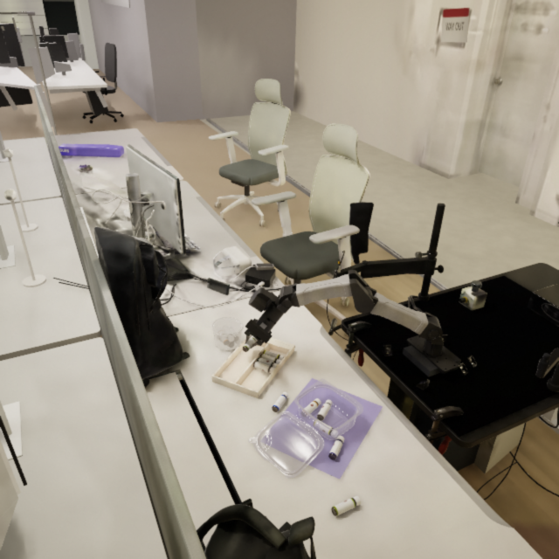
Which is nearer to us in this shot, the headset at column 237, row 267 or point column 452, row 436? point column 452, row 436
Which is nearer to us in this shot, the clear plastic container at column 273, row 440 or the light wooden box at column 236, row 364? the clear plastic container
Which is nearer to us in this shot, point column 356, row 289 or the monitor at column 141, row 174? point column 356, row 289
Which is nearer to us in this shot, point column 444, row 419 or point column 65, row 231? point column 444, row 419
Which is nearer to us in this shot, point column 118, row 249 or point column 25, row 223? point column 118, row 249
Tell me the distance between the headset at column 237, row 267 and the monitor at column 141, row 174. 0.70 m
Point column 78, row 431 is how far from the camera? 1.52 m
